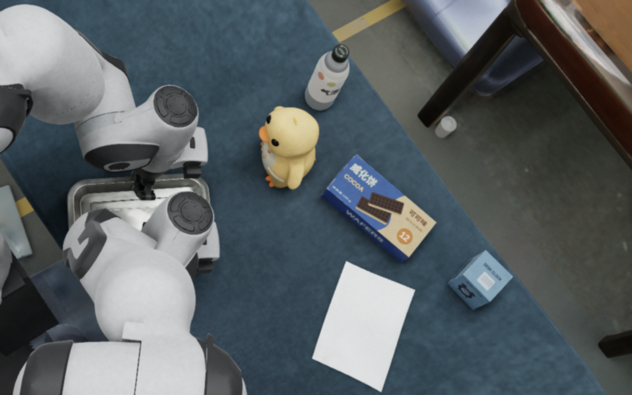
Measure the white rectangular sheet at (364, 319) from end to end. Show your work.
Real size ≈ 20.1 cm
Endpoints: (346, 374), (379, 276)
Size in pixels = √((379 − 346)² + (374 − 276)²) = 103 px
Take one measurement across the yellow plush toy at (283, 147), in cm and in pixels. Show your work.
Real size ≈ 10.6 cm
Endpoints: (260, 144), (315, 151)
Size in pixels = √((315 − 260)² + (151 − 144)²) = 55 px
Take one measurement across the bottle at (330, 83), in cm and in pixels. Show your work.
Real size ≈ 6.2 cm
Endpoints: (312, 74), (340, 88)
Size in pixels = √((340 − 312)² + (88 − 74)²) = 31 px
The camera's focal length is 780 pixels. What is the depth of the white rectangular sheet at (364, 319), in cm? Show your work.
Depth = focal length × real size / size in pixels = 780 × 20.1 / 103 = 152.2 cm
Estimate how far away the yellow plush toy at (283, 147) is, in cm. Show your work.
Depth = focal length × real size / size in pixels = 780 × 10.6 / 55 = 150.3 cm
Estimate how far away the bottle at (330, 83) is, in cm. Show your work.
Depth = focal length × real size / size in pixels = 780 × 6.2 / 31 = 156.0 cm
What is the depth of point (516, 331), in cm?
154.7
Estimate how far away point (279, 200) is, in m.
1.529
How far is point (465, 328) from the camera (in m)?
1.527
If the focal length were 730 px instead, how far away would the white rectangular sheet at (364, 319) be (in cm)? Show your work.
Depth = focal length × real size / size in pixels = 730 × 20.1 / 103 = 142.5 cm
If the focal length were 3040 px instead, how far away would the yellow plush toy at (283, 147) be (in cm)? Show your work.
Depth = focal length × real size / size in pixels = 3040 × 10.6 / 55 = 585.9 cm
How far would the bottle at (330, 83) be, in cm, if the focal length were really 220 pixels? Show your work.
Depth = focal length × real size / size in pixels = 220 × 6.2 / 31 = 44.0 cm
